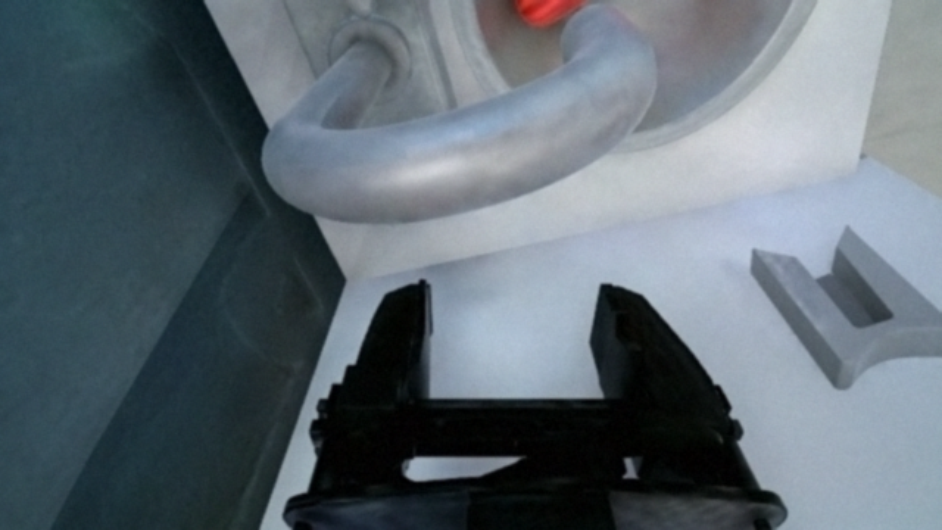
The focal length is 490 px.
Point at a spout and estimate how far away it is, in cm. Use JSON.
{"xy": [530, 143], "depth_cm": 8.4}
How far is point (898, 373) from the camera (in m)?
0.17
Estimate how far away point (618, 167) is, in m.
0.26
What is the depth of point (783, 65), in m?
0.23
